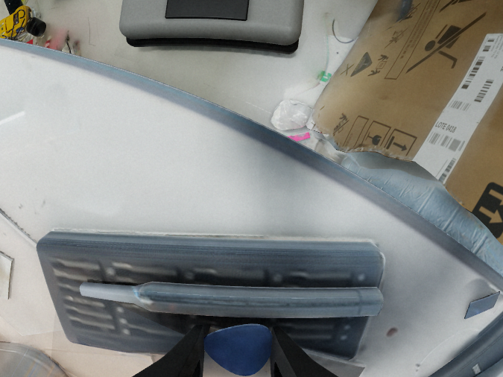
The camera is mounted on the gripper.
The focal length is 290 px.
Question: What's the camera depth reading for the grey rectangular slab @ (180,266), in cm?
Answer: 10.9 cm.

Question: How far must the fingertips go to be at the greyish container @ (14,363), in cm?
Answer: 16.8 cm.

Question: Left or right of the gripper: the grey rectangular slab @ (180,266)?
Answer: Left.

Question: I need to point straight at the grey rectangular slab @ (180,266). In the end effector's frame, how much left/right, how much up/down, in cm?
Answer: 2.2 cm to the left, then 2.8 cm up.

